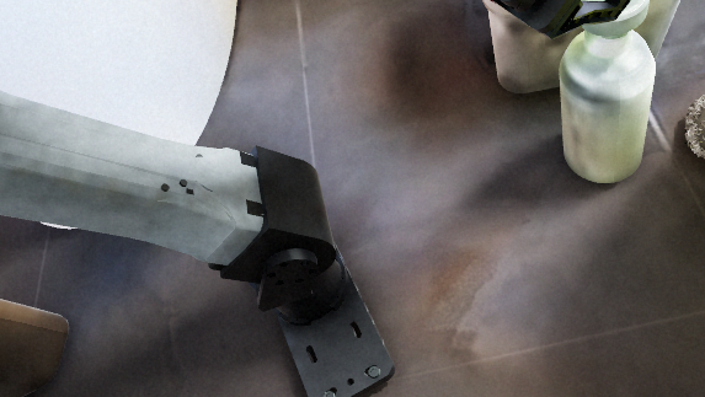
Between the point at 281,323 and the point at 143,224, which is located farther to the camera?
the point at 281,323

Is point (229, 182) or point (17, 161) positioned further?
point (229, 182)

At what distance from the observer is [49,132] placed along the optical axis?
0.979 feet

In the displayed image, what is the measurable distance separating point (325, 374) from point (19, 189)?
0.256 meters

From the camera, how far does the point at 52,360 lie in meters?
0.541

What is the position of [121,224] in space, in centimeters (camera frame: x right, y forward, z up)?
(-13.1, 33.5, -1.5)

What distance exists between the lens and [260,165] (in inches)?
14.90

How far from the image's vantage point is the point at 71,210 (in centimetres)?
31.5

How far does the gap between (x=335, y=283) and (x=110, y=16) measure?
296 millimetres

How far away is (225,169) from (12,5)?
0.210m

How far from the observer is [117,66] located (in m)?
0.527

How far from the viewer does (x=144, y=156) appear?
0.327m

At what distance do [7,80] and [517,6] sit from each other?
392mm

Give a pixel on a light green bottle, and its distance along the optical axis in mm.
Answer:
[604, 107], 403 mm

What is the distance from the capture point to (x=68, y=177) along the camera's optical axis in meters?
0.297

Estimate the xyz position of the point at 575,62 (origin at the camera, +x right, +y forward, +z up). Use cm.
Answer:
(15.5, 40.4, 9.5)

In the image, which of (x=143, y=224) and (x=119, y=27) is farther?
(x=119, y=27)

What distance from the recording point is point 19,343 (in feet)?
1.676
